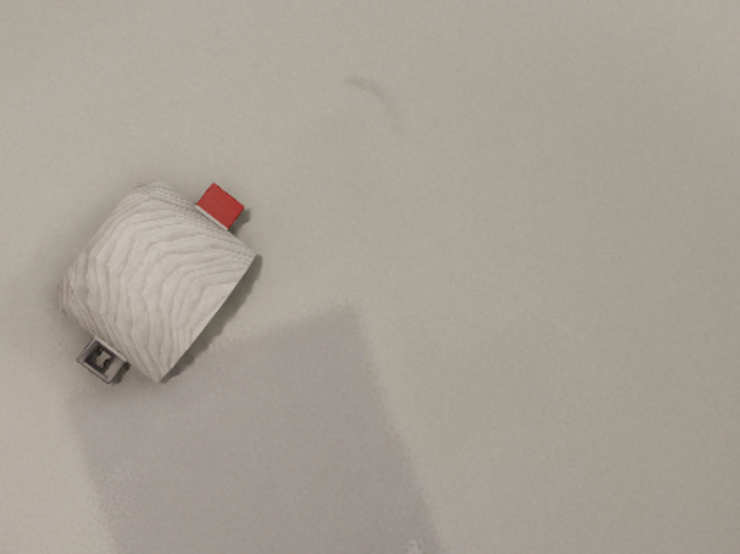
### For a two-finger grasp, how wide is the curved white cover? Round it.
~0.07 m.

